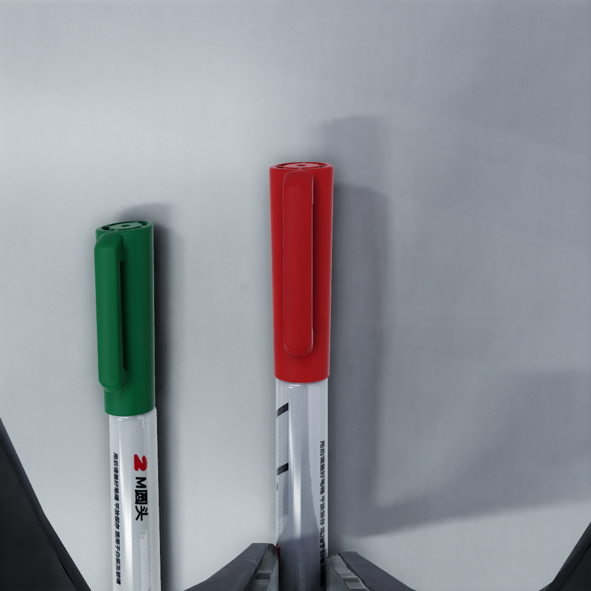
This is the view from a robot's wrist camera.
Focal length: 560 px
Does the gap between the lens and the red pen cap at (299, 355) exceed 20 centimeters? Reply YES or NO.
NO
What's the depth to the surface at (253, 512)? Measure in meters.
Its depth is about 0.132 meters.
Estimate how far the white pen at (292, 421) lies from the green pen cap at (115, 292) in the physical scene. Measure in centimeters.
Roughly 4.4 centimeters in a straight line.
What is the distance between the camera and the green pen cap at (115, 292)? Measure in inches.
The green pen cap at (115, 292) sits about 4.5 inches away.
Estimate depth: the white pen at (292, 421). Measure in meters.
Somewhere near 0.106 meters.
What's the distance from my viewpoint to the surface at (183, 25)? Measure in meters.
Its depth is about 0.122 meters.
